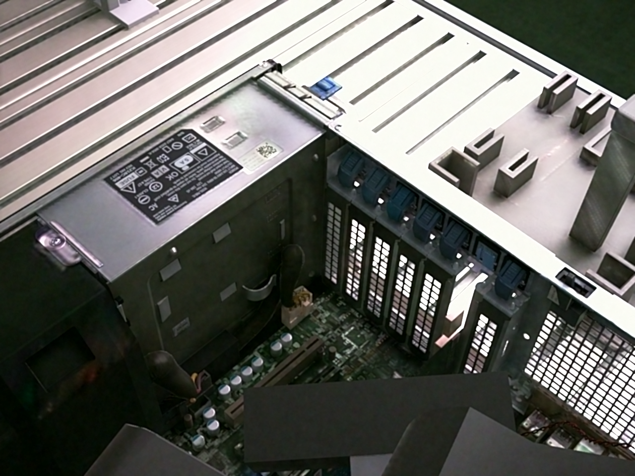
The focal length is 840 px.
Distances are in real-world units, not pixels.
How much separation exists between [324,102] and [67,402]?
0.236 metres

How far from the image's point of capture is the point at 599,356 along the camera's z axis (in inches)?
18.57

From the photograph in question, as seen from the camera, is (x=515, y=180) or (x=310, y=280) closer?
(x=310, y=280)

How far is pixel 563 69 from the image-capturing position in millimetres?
819

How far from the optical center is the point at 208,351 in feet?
1.822

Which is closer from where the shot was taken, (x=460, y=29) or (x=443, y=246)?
(x=443, y=246)

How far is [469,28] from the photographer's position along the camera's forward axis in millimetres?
861

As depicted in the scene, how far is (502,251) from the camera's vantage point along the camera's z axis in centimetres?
48.3

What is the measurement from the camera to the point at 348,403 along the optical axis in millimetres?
284

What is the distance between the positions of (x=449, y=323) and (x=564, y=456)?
37.4 cm

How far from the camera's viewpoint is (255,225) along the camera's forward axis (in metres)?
0.518

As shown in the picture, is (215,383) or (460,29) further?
(460,29)

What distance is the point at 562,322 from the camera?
0.478 m

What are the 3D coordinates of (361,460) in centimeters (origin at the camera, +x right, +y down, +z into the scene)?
(1.4, 7.3, 27.6)

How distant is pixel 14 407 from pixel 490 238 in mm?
261

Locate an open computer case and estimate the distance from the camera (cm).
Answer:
(112, 243), 45.5 cm

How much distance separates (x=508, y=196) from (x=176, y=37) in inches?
14.48

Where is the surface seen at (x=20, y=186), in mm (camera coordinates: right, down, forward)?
(-250, -44, 707)
